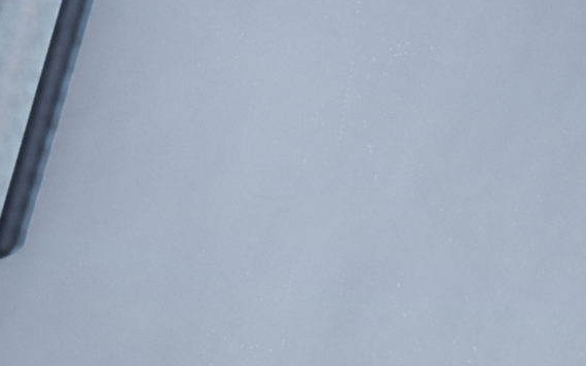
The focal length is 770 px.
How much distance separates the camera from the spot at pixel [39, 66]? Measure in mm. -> Roughly 707mm.
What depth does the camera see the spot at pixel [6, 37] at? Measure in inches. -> That's 26.2in.
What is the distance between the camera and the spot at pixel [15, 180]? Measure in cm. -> Estimated at 75.2cm.
